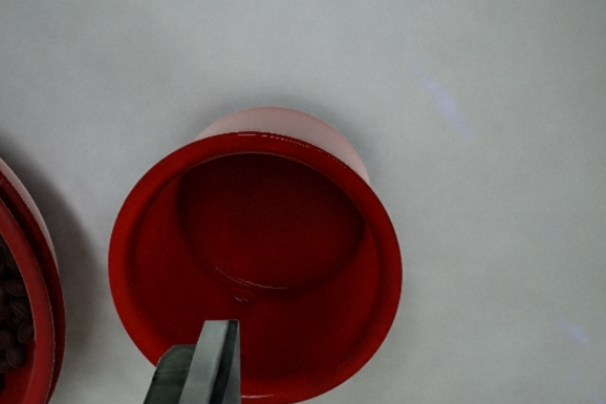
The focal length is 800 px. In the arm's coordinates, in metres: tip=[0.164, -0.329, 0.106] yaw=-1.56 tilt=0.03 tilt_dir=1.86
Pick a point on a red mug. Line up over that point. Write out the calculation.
Red mug: pixel (273, 178)
Spot straight below the gripper: (395, 159)
Error right in the image ≈ -0.048 m
Error up in the image ≈ -0.007 m
Image right, in the arm's axes = (cos(yaw), sin(yaw)) = (cos(-1.56), sin(-1.56)) = (0.011, -1.000)
Image up, in the arm's axes = (-sin(yaw), cos(yaw)) = (1.000, 0.011)
Move = error right * image right + error up * image up = -0.048 * (0.011, -1.000) + (-0.007) * (1.000, 0.011) = (-0.008, 0.048) m
Goal = tip + move = (0.164, -0.329) + (-0.008, 0.048) = (0.156, -0.281) m
Distance to move = sqrt((-0.008)^2 + 0.048^2) = 0.049 m
Lined up before the move (within 0.02 m)? 0.049 >= 0.02, so no
